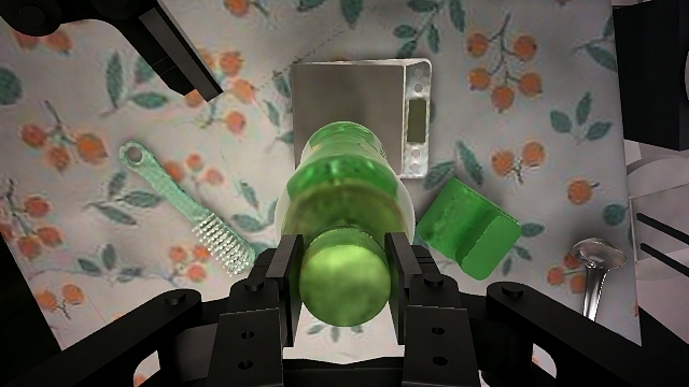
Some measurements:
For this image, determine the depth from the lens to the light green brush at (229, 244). Maybe 16.4 inches.
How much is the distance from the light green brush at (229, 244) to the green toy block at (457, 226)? roughly 8.4 inches
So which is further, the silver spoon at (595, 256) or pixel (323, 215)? Farther: the silver spoon at (595, 256)
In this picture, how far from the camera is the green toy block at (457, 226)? Depth: 15.2 inches.
